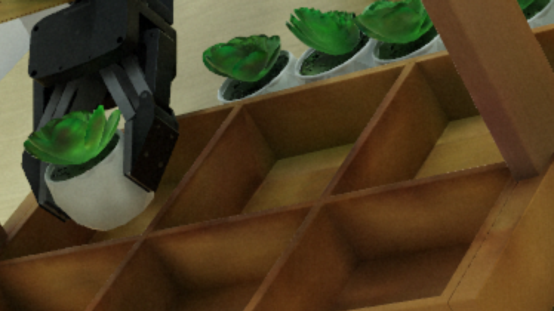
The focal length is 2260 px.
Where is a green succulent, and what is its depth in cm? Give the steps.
Position in the image: (107, 200)
Opposite edges: (65, 114), (113, 227)
Apparent span = sqrt((113 - 65)**2 + (227 - 114)**2) = 123 px
Real span ~ 7.8 cm
Distance from the camera = focal length * real span / apparent span = 2260 * 7.8 / 123 = 143.3 cm
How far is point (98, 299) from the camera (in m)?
1.294
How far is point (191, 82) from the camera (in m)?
1.636
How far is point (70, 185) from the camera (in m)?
1.378
